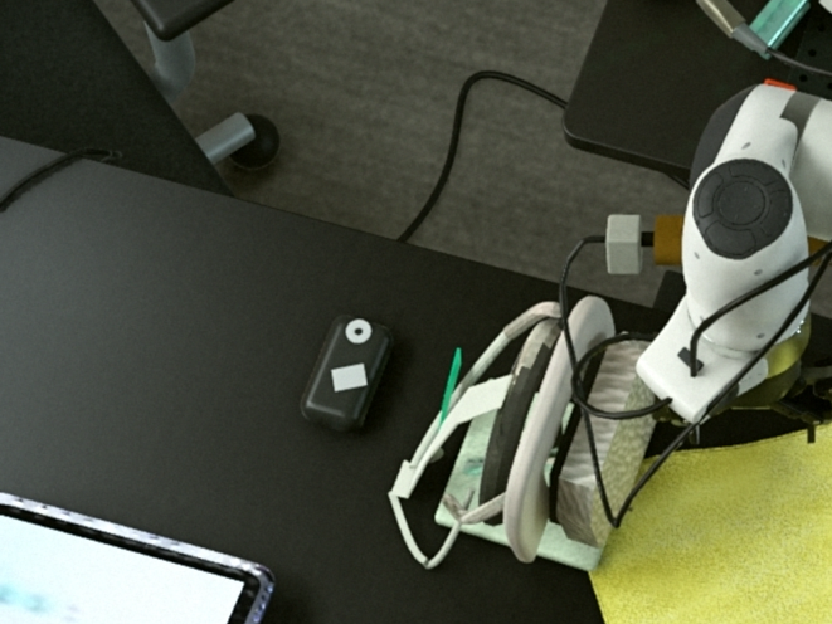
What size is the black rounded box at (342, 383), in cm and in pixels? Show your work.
Physical size ≈ 9.9 cm
Endpoints: (326, 426), (367, 322)
Size in the image = √((367 - 326)² + (426 - 322)²) = 112 px
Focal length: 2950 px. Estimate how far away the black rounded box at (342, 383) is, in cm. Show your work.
Depth = focal length × physical size / size in the image = 2950 × 9.9 / 112 = 260.8 cm
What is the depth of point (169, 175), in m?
3.102
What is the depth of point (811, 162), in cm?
204.6
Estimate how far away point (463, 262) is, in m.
2.651
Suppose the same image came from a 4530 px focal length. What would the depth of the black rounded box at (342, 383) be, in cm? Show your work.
Depth = focal length × physical size / size in the image = 4530 × 9.9 / 112 = 400.4 cm
